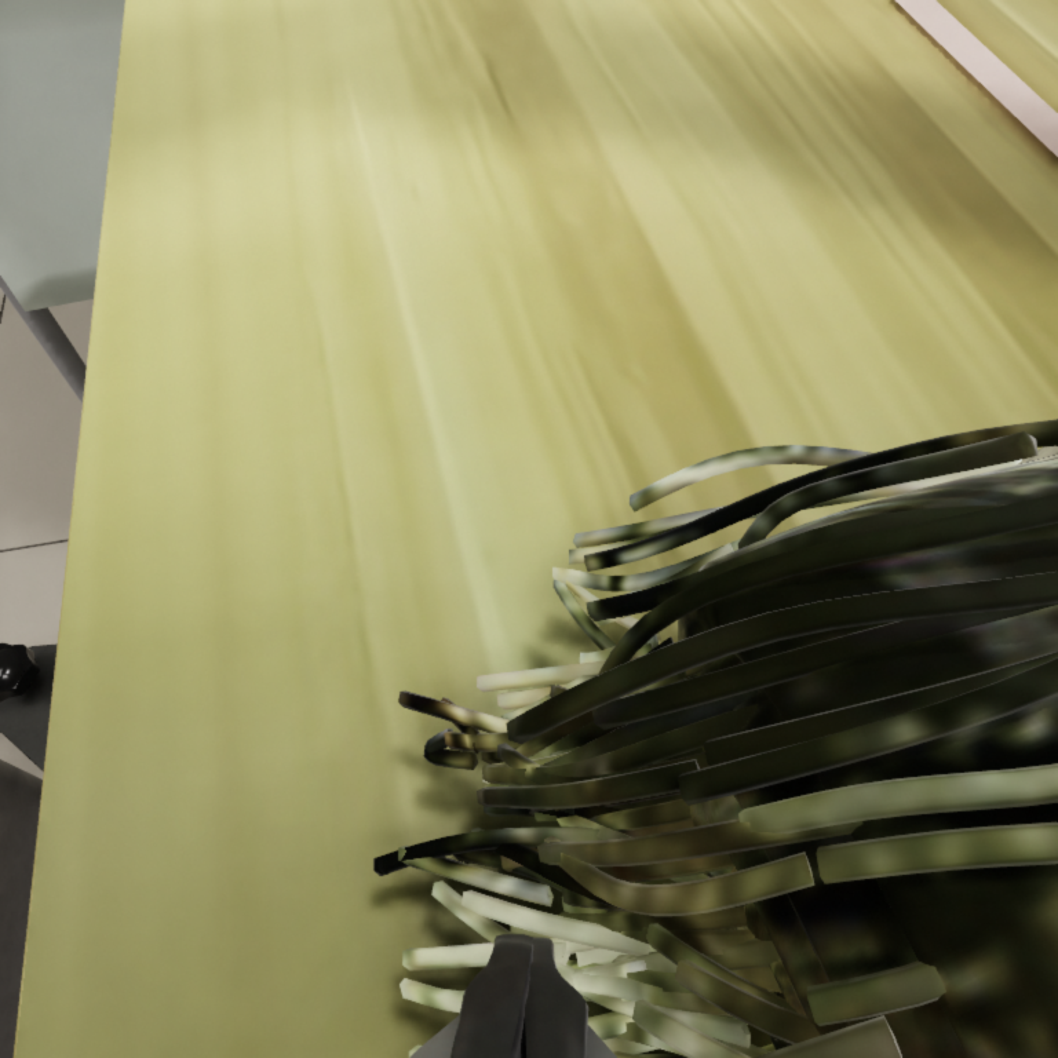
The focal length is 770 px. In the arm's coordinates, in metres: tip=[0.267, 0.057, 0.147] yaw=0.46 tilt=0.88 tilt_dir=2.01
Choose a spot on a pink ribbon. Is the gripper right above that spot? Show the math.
Pink ribbon: at (937, 22)
Going straight down, the gripper lands at: (505, 995)
Offset right in the picture ≈ 0.192 m
Offset up in the picture ≈ 0.384 m
Picture right, in the arm's axes = (cos(yaw), sin(yaw)) = (cos(0.46), sin(0.46)) = (0.896, 0.444)
Picture up, in the arm's axes = (-sin(yaw), cos(yaw)) = (-0.444, 0.896)
Move = offset right × picture right + offset up × picture up = 0.192 × (0.896, 0.444) + 0.384 × (-0.444, 0.896) = (0.002, 0.429) m
Target = tip + move = (0.267, 0.057) + (0.002, 0.429) = (0.269, 0.486) m
Length of the move = √(0.002² + 0.429²) = 0.429 m
Lined up (within 0.02 m)? 0.429 ≥ 0.02, so no
